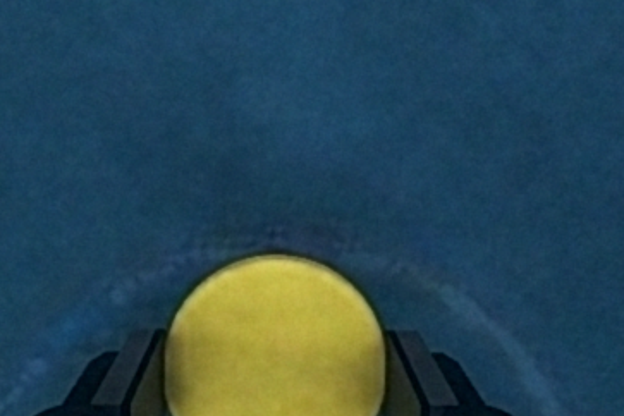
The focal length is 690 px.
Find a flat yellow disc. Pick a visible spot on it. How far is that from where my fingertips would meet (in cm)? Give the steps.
Where the fingertips would meet: at (275, 381), depth ≈ 14.6 cm
Flat yellow disc: at (282, 401), depth ≈ 14.8 cm
Ahead = object depth - fingertip depth = 14.8 - 14.6 = 0.2 cm
Right of the fingertips ≈ 0.1 cm
Down from the fingertips ≈ 0.5 cm
Straight-line distance = sqrt(ahead^2 + right^2 + down^2) = sqrt(0.2^2 + 0.1^2 + 0.5^2) = 0.5 cm
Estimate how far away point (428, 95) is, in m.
0.229
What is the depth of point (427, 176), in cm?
23.2
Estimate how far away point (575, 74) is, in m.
0.231
